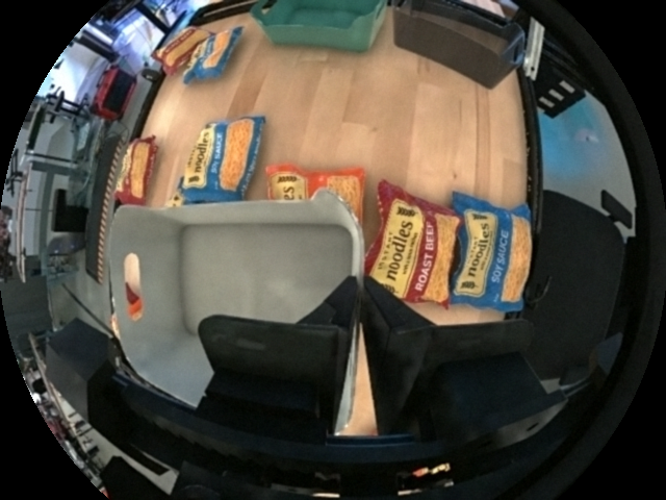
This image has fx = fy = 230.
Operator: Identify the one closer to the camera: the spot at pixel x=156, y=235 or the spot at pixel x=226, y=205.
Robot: spot at pixel x=226, y=205
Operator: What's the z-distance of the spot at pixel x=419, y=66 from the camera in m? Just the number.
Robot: 0.256
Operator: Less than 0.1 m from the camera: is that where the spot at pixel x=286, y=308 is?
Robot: nope
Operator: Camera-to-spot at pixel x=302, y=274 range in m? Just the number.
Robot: 0.183
